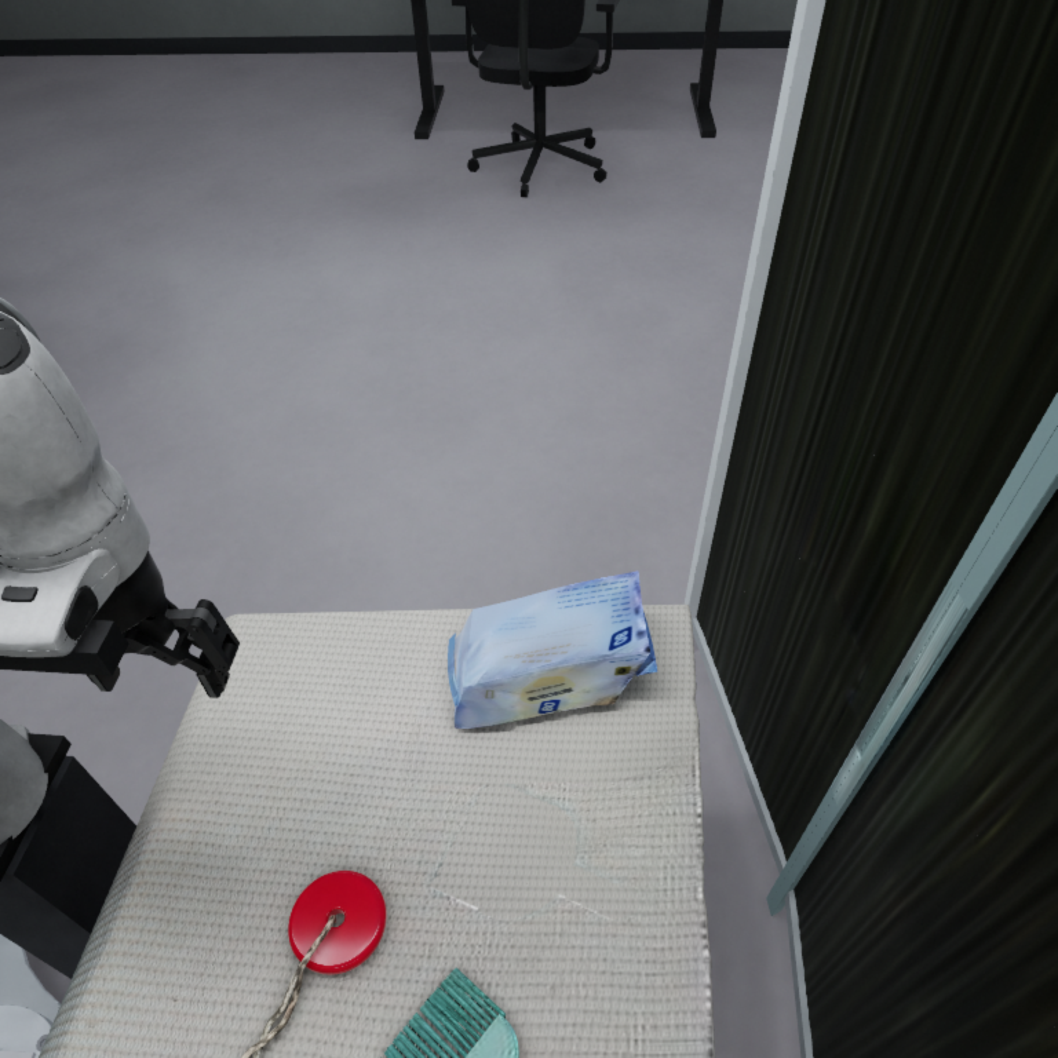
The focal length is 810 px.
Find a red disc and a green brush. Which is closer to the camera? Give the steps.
Red disc: pixel (339, 891), depth ≈ 84.0 cm
Green brush: pixel (502, 1040), depth ≈ 75.1 cm
Depths: 75.1 < 84.0
Closer: green brush
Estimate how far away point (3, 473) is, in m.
0.447
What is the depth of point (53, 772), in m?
0.952
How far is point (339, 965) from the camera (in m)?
0.793
